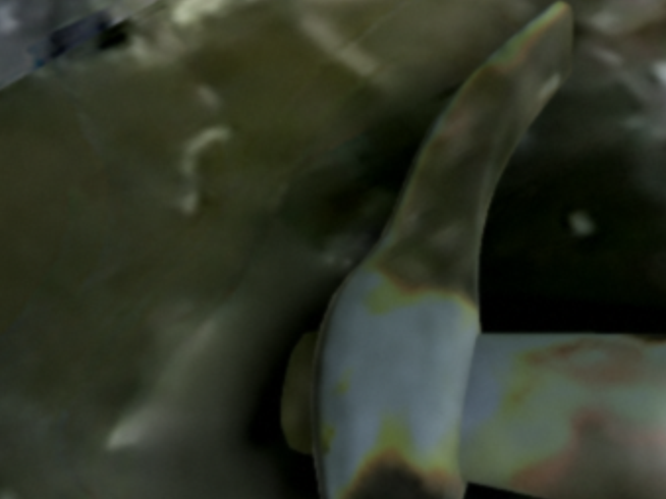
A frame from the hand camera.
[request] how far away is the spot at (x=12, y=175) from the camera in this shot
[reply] 24.0 cm.
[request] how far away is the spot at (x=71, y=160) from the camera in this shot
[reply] 24.2 cm.
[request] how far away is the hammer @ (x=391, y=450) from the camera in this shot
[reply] 17.9 cm.
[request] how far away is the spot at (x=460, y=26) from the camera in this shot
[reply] 26.2 cm.
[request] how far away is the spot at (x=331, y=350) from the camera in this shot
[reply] 18.8 cm.
